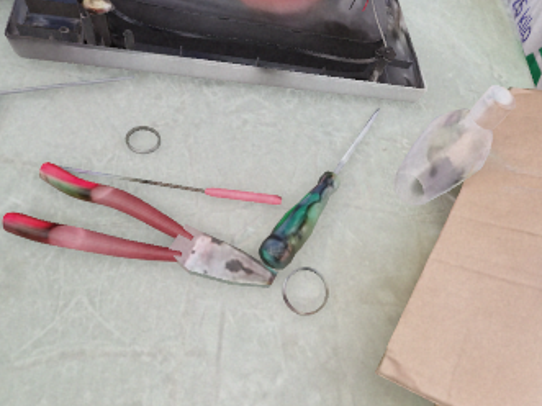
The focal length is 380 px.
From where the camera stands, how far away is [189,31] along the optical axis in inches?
15.74

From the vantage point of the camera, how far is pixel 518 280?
25.7 centimetres

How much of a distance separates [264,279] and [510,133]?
0.989 ft

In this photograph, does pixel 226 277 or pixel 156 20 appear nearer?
pixel 226 277

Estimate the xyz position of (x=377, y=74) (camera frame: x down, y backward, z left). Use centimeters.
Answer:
(-16.5, -45.1, -13.9)

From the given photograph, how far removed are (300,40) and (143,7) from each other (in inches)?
6.06

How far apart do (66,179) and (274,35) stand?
23.8 cm

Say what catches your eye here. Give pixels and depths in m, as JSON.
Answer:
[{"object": "translucent plastic bottle", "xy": [434, 167], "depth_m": 0.338}, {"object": "green handled screwdriver", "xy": [313, 202], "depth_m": 0.368}]

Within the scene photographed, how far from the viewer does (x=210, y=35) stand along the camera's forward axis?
403 mm

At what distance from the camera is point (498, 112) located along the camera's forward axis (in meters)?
0.28

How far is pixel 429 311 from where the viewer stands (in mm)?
274

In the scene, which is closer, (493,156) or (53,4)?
(493,156)

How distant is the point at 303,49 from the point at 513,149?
0.829 ft

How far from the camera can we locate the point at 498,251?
28.1 cm

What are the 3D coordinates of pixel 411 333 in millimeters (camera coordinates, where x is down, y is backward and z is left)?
(96, -270, -107)

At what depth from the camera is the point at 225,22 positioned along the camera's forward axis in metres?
0.39

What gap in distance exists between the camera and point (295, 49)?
1.345ft
